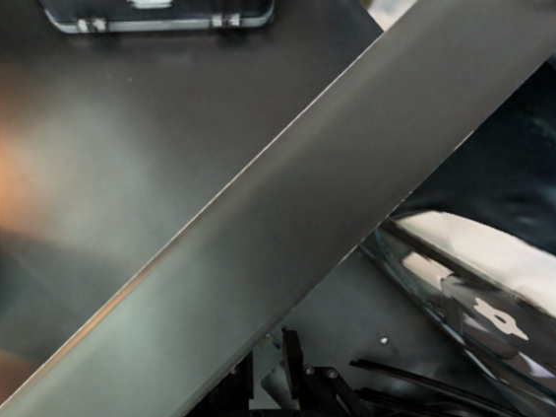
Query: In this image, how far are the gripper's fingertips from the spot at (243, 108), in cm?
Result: 15.4 centimeters from the fingertips.
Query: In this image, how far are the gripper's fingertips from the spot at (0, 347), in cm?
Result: 18.5 centimeters from the fingertips.
